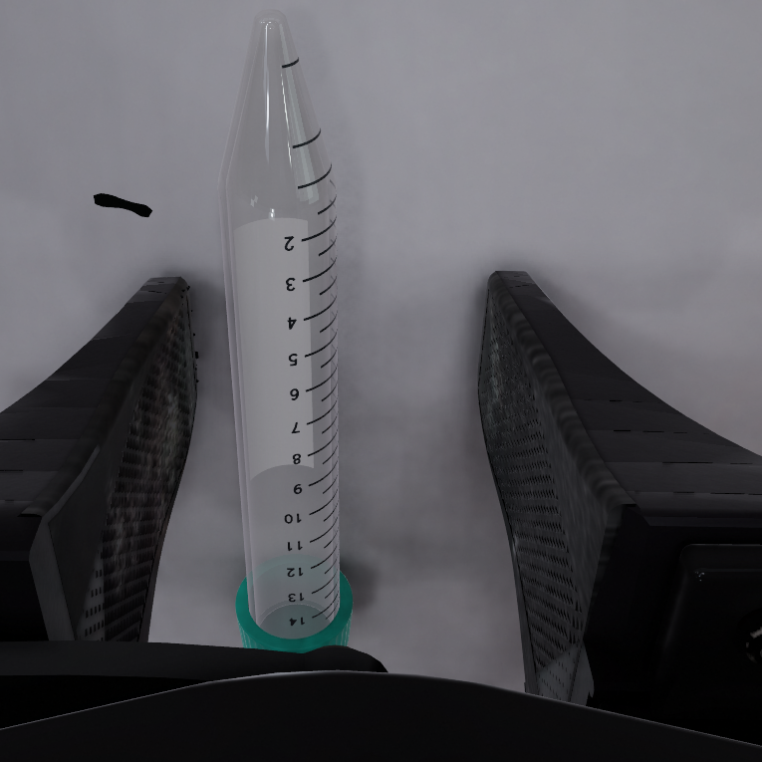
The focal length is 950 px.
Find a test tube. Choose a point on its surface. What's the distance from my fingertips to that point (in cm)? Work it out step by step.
Where the fingertips would meet: pixel (337, 334), depth ~ 14.8 cm
Test tube: pixel (289, 186), depth ~ 11.9 cm
Ahead = object depth - fingertip depth = 11.9 - 14.8 = -2.9 cm
Right of the fingertips ~ -0.6 cm
Down from the fingertips ~ -2.0 cm
Straight-line distance = sqrt(ahead**2 + right**2 + down**2) = sqrt((-2.9)**2 + (-0.6)**2 + (-2.0)**2) = 3.6 cm
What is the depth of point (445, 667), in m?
0.204
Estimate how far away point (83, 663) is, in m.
0.071
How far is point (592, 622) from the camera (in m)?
0.085
